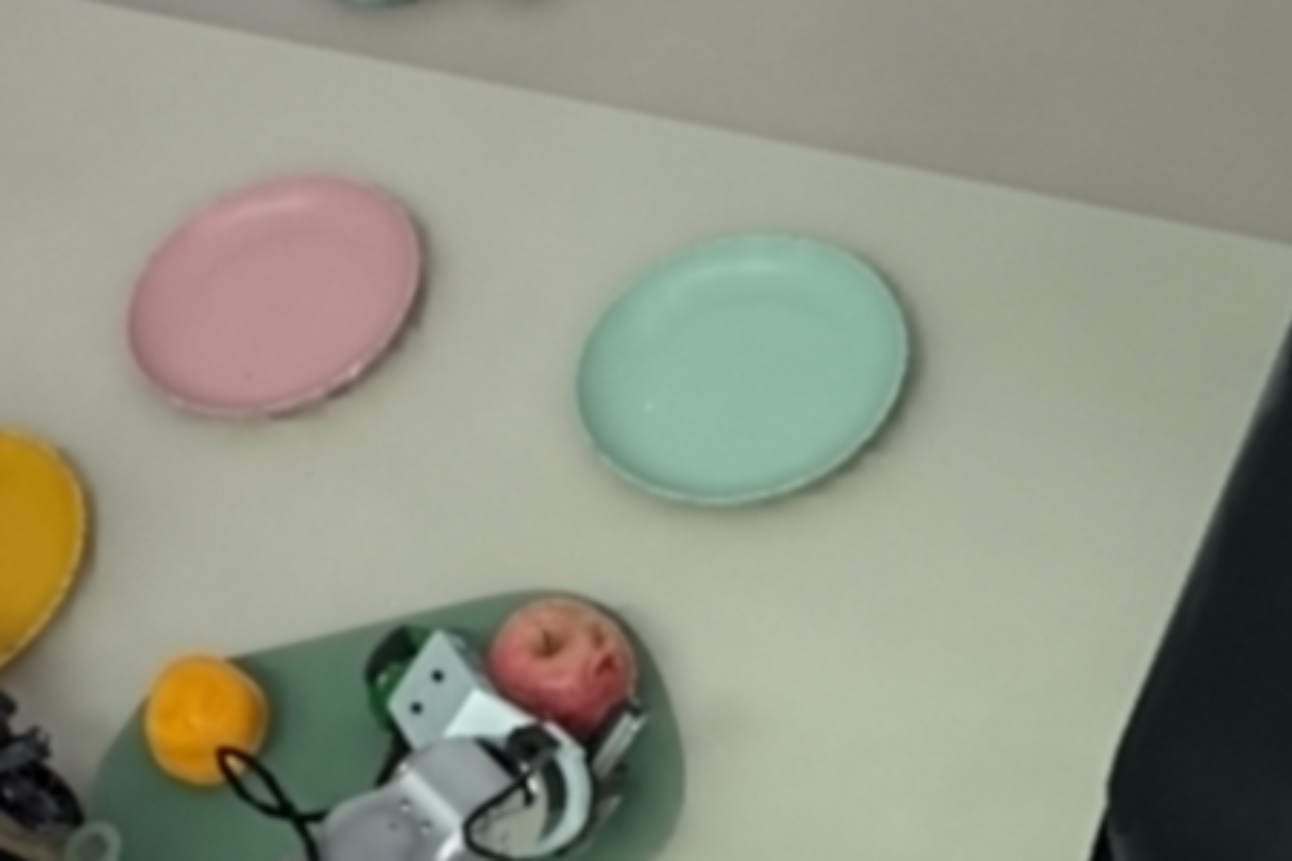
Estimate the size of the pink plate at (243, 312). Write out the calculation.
Real span ≈ 18.9 cm
Edge pixels: (135, 364), (410, 227)
Span in pixels = √((410 − 135)² + (364 − 227)²) = 307 px
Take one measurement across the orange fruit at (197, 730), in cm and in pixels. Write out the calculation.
Real span ≈ 6.3 cm
Edge pixels: (176, 774), (231, 665)
Span in pixels = √((231 − 176)² + (774 − 665)²) = 122 px
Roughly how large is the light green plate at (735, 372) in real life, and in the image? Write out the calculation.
Real span ≈ 18.6 cm
Edge pixels: (575, 370), (902, 370)
Span in pixels = 902 − 575 = 327 px
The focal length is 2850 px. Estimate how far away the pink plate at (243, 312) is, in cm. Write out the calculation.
Depth = focal length × real span / span in pixels = 2850 × 18.9 / 307 = 175.5 cm
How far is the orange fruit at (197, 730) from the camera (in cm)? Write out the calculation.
Depth = focal length × real span / span in pixels = 2850 × 6.3 / 122 = 147.2 cm
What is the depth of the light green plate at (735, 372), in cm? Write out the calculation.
Depth = focal length × real span / span in pixels = 2850 × 18.6 / 327 = 162.1 cm
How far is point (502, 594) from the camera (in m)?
1.56
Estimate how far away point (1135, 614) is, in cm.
144.0
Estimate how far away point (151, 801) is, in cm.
153.5
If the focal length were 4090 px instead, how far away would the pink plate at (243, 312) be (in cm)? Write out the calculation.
Depth = focal length × real span / span in pixels = 4090 × 18.9 / 307 = 251.8 cm
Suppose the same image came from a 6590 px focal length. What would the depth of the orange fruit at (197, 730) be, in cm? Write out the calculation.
Depth = focal length × real span / span in pixels = 6590 × 6.3 / 122 = 340.3 cm
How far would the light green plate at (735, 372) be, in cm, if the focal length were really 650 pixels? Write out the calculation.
Depth = focal length × real span / span in pixels = 650 × 18.6 / 327 = 37.0 cm
